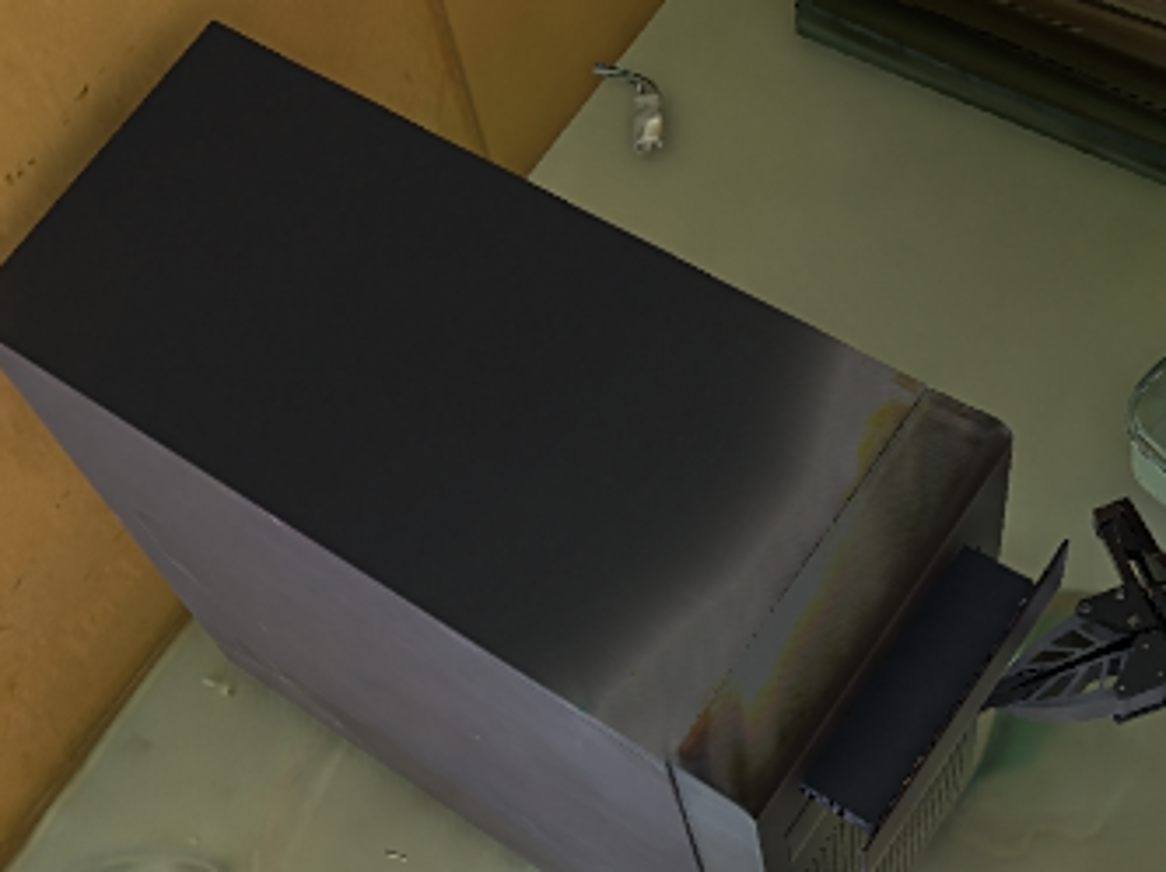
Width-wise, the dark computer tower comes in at 48.9 centimetres.
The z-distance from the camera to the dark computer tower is 74.5 centimetres.
